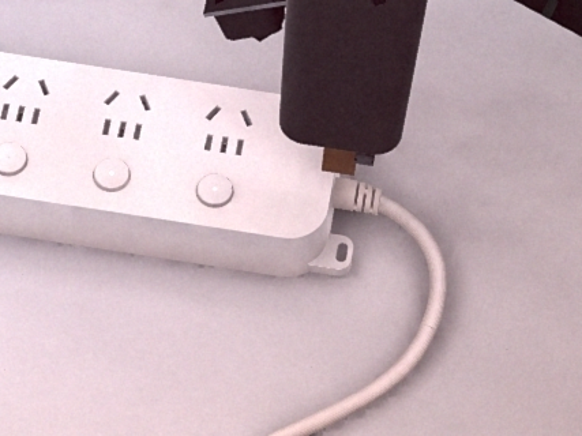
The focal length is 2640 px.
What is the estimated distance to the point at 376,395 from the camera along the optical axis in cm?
104.4

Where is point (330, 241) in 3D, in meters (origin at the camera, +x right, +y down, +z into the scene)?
(0.016, 0.010, 1.076)

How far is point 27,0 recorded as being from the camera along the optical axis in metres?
1.140

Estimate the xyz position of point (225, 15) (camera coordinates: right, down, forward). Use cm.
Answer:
(-2.4, -7.6, 98.7)

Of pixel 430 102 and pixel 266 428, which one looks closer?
pixel 266 428

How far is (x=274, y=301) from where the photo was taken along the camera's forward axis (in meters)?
1.071

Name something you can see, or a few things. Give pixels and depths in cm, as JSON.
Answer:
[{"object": "white power cord", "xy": [440, 285], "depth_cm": 106.1}]

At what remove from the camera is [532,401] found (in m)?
1.053

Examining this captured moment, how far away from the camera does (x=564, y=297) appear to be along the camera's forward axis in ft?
3.533

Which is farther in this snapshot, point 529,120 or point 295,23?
point 529,120

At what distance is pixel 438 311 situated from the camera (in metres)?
1.057

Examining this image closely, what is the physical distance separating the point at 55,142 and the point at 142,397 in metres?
0.110

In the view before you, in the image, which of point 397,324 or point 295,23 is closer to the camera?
point 295,23

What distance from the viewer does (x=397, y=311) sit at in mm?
1071

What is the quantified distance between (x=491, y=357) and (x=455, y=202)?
0.073m

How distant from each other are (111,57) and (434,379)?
202 mm

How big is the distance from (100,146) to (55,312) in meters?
0.070

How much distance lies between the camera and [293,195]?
1060mm
